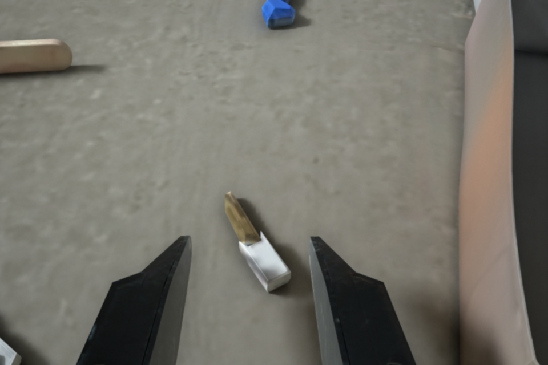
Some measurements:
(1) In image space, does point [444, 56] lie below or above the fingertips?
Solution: above
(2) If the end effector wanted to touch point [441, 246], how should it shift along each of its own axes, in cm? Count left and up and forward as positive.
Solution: -6.3, -1.5, 2.5
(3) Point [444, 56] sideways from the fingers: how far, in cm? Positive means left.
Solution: -8.5
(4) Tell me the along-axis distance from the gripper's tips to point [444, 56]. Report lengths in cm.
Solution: 10.7
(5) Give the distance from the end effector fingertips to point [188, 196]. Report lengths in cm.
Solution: 4.8
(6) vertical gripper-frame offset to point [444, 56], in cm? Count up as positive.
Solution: 3.4
